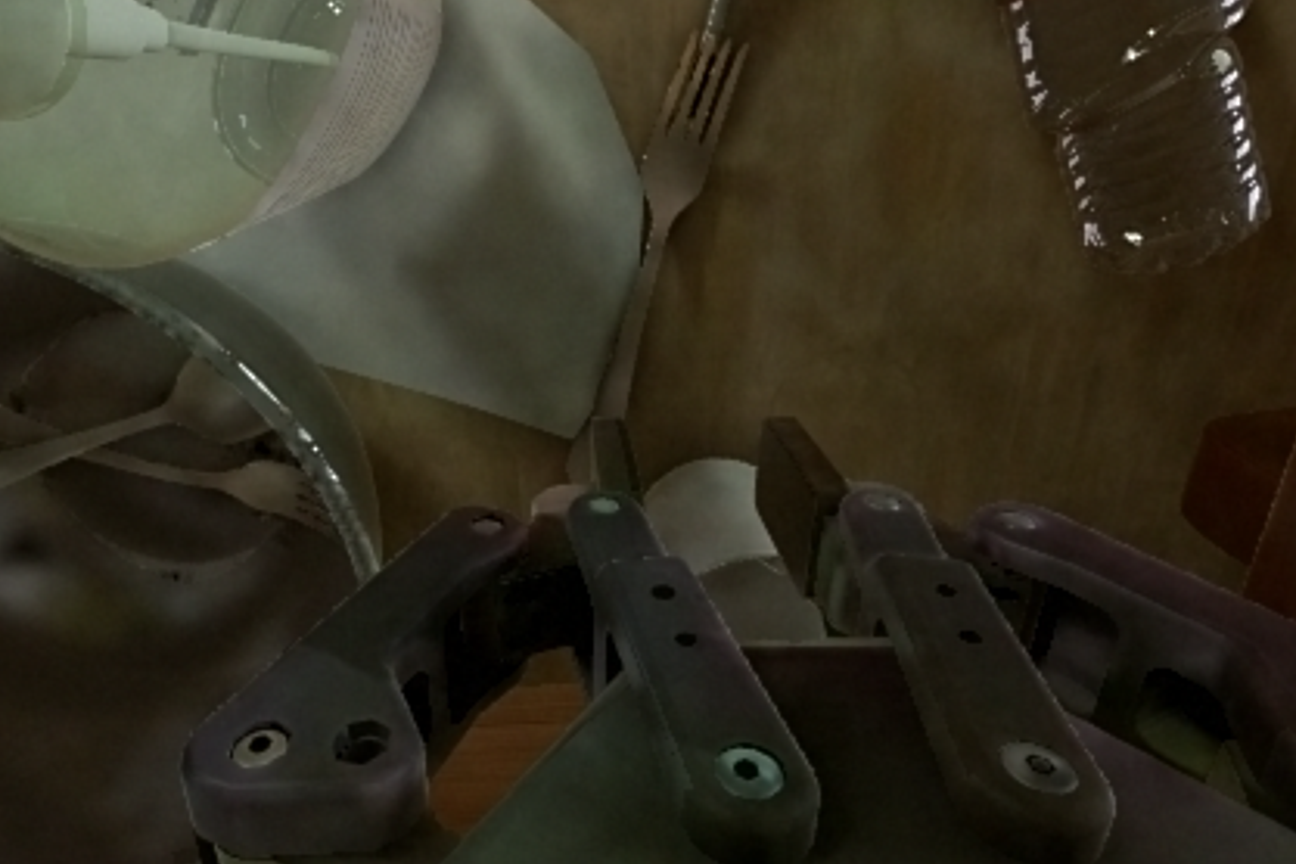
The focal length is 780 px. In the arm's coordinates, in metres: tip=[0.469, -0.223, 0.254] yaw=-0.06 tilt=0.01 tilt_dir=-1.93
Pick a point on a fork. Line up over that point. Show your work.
Fork: at (669, 181)
Where the gripper would land: (622, 278)
Gap right in the image ≈ 0.017 m
Gap up in the image ≈ 0.039 m
Image right, in the arm's axes = (cos(yaw), sin(yaw)) = (cos(-0.06), sin(-0.06)) = (0.998, -0.060)
Image up, in the arm's axes = (-sin(yaw), cos(yaw)) = (0.060, 0.998)
Move = gap right × image right + gap up × image up = 0.017 × (0.998, -0.060) + 0.039 × (0.060, 0.998) = (0.019, 0.038) m
New position = tip + move = (0.469, -0.223) + (0.019, 0.038) = (0.488, -0.185) m
Length of the move = √(0.019² + 0.038²) = 0.042 m
Lined up before the move (within 0.02 m)? 0.042 ≥ 0.02, so no
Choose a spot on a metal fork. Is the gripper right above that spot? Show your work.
Metal fork: at (268, 477)
Where the gripper would land: (622, 278)
Gap right in the image ≈ -0.153 m
Gap up in the image ≈ -0.078 m
Image right, in the arm's axes = (cos(yaw), sin(yaw)) = (cos(-0.06), sin(-0.06)) = (0.998, -0.060)
Image up, in the arm's axes = (-sin(yaw), cos(yaw)) = (0.060, 0.998)
Move = gap right × image right + gap up × image up = -0.153 × (0.998, -0.060) + (-0.078) × (0.060, 0.998) = (-0.157, -0.069) m
New position = tip + move = (0.469, -0.223) + (-0.157, -0.069) = (0.312, -0.292) m
Length of the move = √((-0.157)² + (-0.069)²) = 0.171 m
Lined up (within 0.02 m)? 0.171 ≥ 0.02, so no
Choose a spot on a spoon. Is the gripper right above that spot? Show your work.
Spoon: at (209, 402)
Where the gripper would land: (622, 278)
Gap right in the image ≈ -0.176 m
Gap up in the image ≈ -0.047 m
Image right, in the arm's axes = (cos(yaw), sin(yaw)) = (cos(-0.06), sin(-0.06)) = (0.998, -0.060)
Image up, in the arm's axes = (-sin(yaw), cos(yaw)) = (0.060, 0.998)
Move = gap right × image right + gap up × image up = -0.176 × (0.998, -0.060) + (-0.047) × (0.060, 0.998) = (-0.178, -0.036) m
New position = tip + move = (0.469, -0.223) + (-0.178, -0.036) = (0.291, -0.259) m
Length of the move = √((-0.178)² + (-0.036)²) = 0.182 m
Lined up (within 0.02 m)? 0.182 ≥ 0.02, so no
